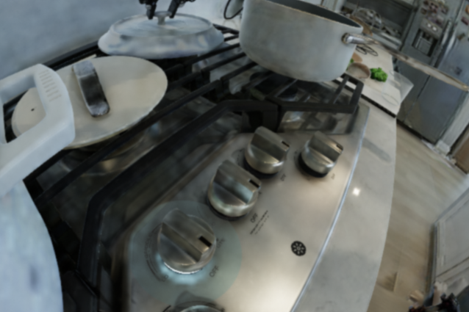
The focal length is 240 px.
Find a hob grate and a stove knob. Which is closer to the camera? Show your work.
Hob grate: pixel (92, 228), depth ~ 14.5 cm
Stove knob: pixel (269, 155), depth ~ 23.2 cm
Compare the depths: 14.5 < 23.2
Answer: hob grate
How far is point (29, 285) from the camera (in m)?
0.07
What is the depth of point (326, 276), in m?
0.19
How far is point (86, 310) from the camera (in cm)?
10.8
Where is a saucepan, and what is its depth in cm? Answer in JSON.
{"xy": [330, 40], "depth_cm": 27.1}
